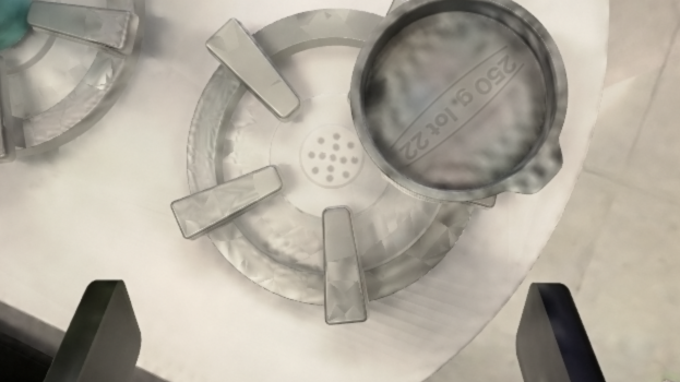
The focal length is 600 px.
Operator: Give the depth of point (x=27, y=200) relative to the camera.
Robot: approx. 28.2 cm
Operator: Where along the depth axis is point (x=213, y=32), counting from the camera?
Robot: approx. 27.8 cm
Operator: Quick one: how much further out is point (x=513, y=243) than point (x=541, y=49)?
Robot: approx. 7.9 cm
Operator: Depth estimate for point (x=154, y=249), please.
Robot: approx. 27.6 cm
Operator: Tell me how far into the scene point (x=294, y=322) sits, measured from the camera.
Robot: approx. 27.0 cm
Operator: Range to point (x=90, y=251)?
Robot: approx. 27.8 cm
